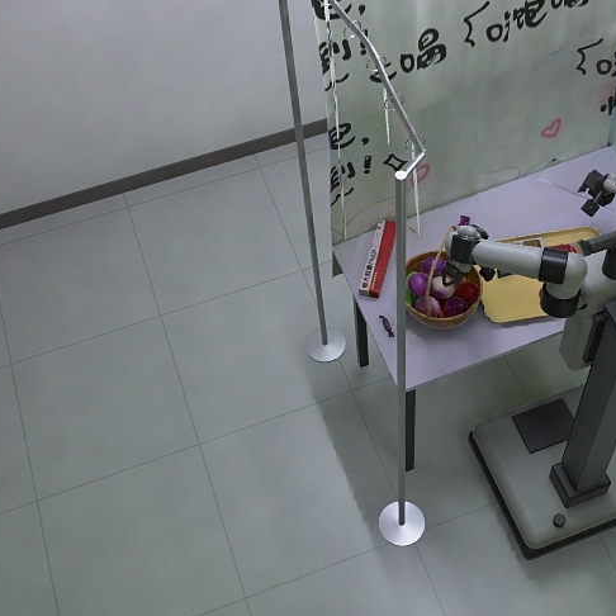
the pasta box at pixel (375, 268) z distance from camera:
10.4 ft
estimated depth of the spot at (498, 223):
10.7 ft
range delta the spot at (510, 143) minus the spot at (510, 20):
1.5 ft
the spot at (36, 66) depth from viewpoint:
12.3 ft
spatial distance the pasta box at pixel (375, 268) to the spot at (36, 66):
5.1 ft
